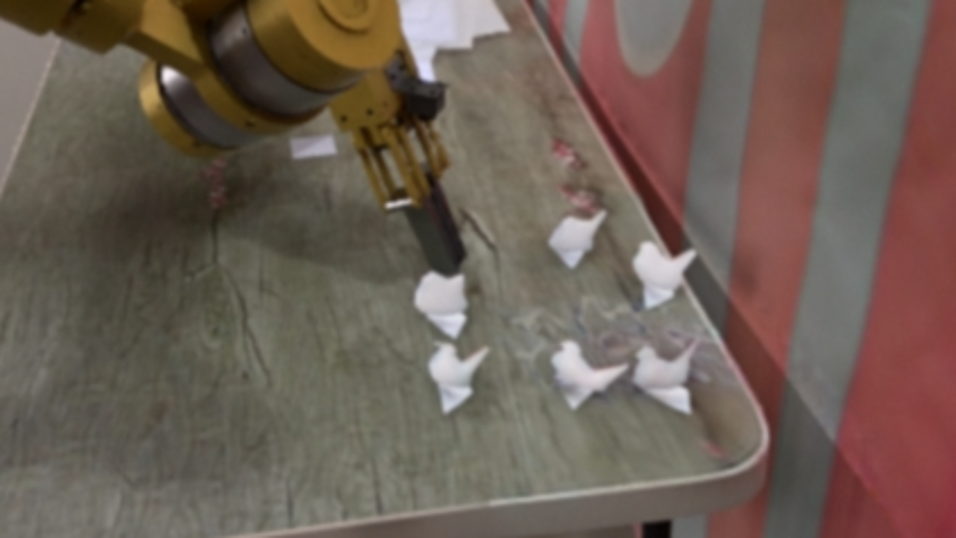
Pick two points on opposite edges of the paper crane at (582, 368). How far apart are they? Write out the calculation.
True size ≈ 4.2 cm
Edge pixels: (563, 349), (604, 390)
Size in the image = sqrt((604 - 563)^2 + (390 - 349)^2) = 58 px
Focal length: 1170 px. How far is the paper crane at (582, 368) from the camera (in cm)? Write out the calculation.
Depth = focal length * true size / size in the image = 1170 * 4.2 / 58 = 84.7 cm
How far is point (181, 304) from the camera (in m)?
0.96
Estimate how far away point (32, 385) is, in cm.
86.9
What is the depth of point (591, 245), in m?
1.01
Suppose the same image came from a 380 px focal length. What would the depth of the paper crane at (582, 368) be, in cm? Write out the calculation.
Depth = focal length * true size / size in the image = 380 * 4.2 / 58 = 27.5 cm
